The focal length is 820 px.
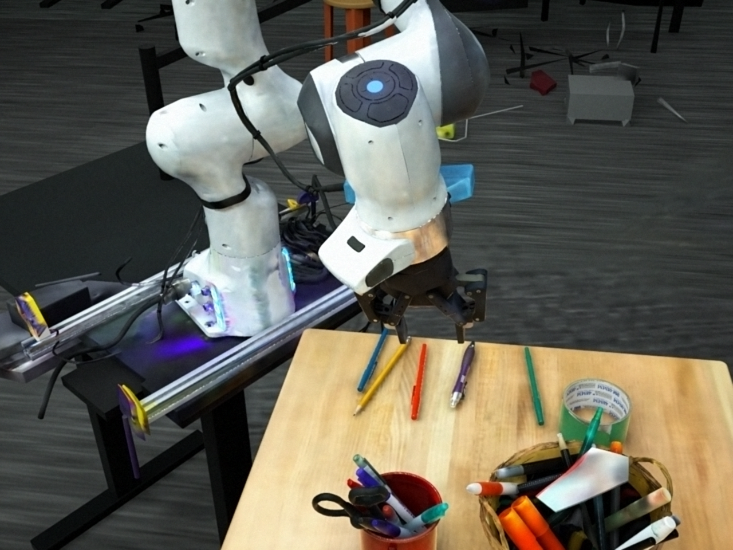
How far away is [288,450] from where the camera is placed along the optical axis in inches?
40.02

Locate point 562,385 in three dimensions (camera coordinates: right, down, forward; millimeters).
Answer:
(262, 148, 1101)

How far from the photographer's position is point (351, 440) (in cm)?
102.8

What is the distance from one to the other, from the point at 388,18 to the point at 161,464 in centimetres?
184.9

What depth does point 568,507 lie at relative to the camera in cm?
77.1

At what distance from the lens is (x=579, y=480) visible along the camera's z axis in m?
0.79

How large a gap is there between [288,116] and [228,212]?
6.54 inches

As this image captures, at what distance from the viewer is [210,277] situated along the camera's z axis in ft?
4.29

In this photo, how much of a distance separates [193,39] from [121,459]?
140.5 cm

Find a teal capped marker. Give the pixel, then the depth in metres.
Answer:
[440,510], 0.783 metres

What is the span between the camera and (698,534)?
894 millimetres

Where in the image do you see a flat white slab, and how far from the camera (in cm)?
[568,489], 78.4 cm

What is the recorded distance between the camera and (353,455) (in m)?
1.01

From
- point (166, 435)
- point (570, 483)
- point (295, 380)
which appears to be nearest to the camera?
point (570, 483)

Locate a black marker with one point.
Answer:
(554, 462)

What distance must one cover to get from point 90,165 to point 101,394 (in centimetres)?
82.9

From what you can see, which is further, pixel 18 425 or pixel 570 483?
pixel 18 425

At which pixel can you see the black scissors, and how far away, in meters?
[368, 498], 0.777 meters

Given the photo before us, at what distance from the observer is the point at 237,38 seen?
1090 mm

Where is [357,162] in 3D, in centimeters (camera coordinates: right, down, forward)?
(-0.8, -9.5, 69.3)

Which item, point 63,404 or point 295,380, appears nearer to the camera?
point 295,380
